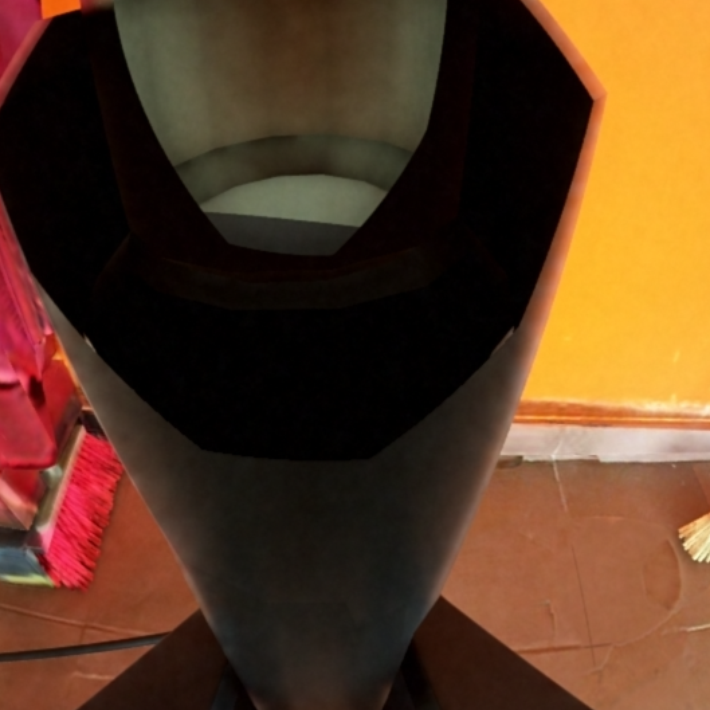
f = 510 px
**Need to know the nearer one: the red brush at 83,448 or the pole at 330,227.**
The pole.

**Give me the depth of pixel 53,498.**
Maybe 27.5 inches.

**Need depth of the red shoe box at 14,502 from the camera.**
The red shoe box at 14,502 sits about 24.1 inches away.

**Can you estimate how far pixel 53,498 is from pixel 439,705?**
It comes to 33.0 inches.

